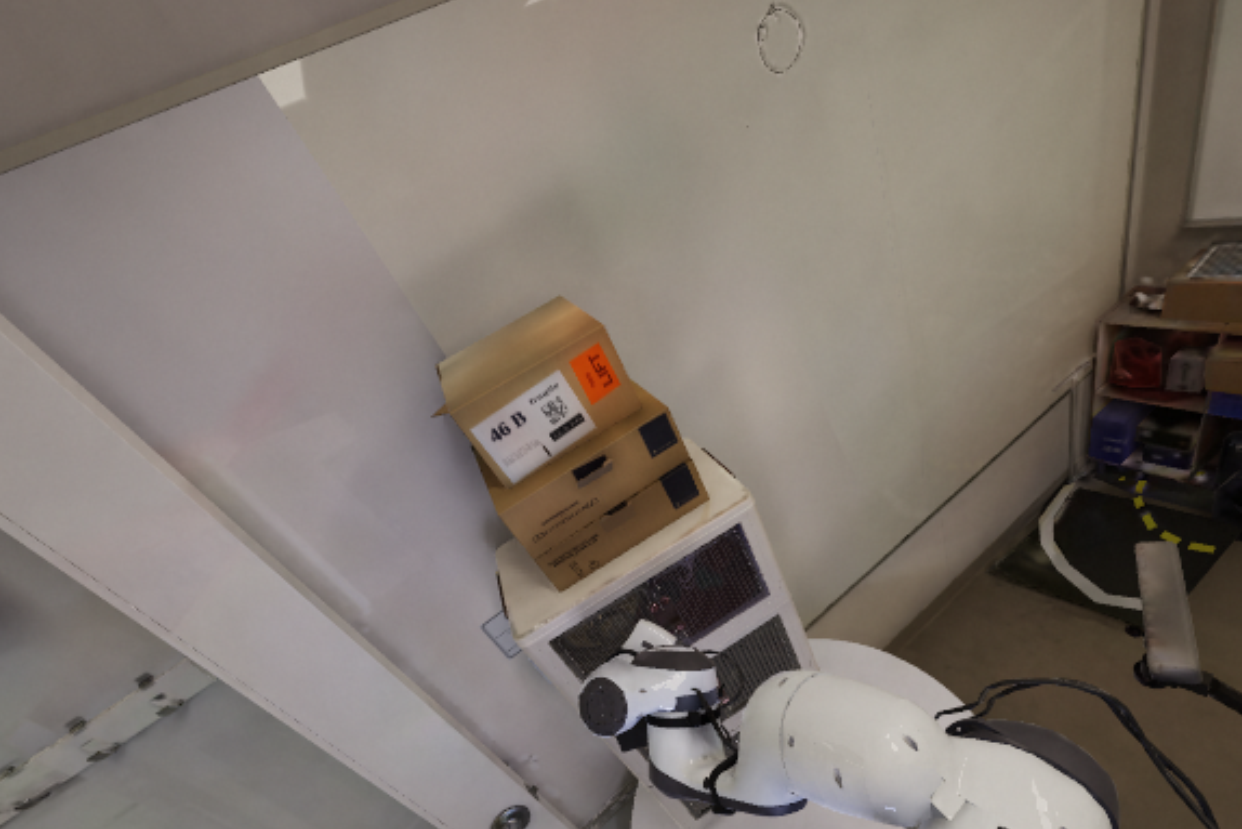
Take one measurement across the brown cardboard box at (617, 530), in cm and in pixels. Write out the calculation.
True size ≈ 31.0 cm
Edge pixels: (547, 575), (700, 478)
Size in the image = sqrt((700 - 547)^2 + (575 - 478)^2) = 181 px
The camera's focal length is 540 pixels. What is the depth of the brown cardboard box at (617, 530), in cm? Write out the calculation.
Distance = focal length * true size / size in the image = 540 * 31.0 / 181 = 92.5 cm
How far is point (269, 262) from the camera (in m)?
0.820
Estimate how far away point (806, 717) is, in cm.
45.9
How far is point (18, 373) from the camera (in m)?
0.633
